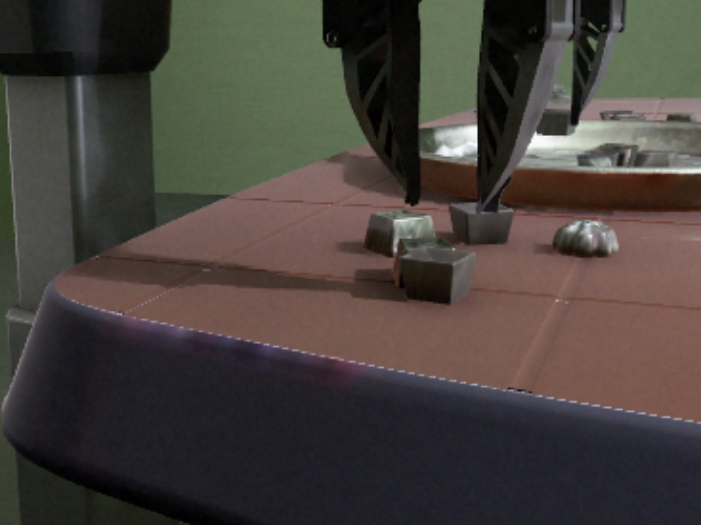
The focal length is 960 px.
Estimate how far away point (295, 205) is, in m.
0.558
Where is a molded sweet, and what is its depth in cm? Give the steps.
Position in the image: (430, 281)
Opposite edges: (401, 271), (471, 279)
Apparent size = √((471 - 401)² + (279 - 271)²) = 70 px
Physical size ≈ 2.6 cm
Distance = focal length × physical size / apparent size = 960 × 2.6 / 70 = 35.7 cm
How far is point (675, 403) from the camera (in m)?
0.252
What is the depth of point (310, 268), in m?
0.407
